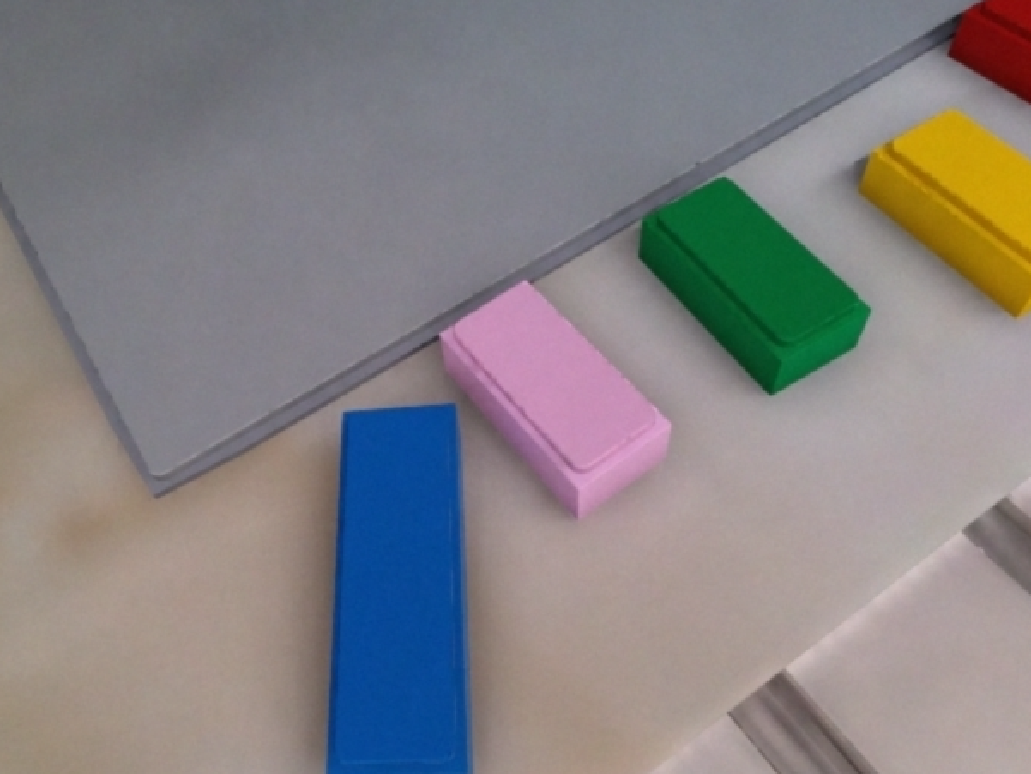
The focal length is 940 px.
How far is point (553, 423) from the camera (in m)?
0.125
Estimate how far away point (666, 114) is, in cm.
16.6
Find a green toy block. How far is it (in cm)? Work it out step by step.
Location: (757, 287)
Opposite edges: (676, 200), (829, 362)
Span in the image = sqrt((829 - 676)^2 + (362 - 200)^2) = 223 px
Actual span: about 3.3 cm
Distance from the camera = focal length * actual span / span in the image = 940 * 3.3 / 223 = 13.9 cm
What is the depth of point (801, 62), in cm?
17.0
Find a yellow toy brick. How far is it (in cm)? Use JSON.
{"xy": [992, 235], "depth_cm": 13.6}
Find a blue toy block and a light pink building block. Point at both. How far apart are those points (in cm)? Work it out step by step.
Blue toy block: pixel (381, 599), depth: about 11.4 cm
Light pink building block: pixel (566, 419), depth: about 12.5 cm
Gap in the image plane: about 3.2 cm
Depth gap = 12.5 - 11.4 = 1.1 cm
Distance = sqrt(gap in the image plane^2 + depth gap^2) = sqrt(3.2^2 + 1.1^2) = 3.4 cm
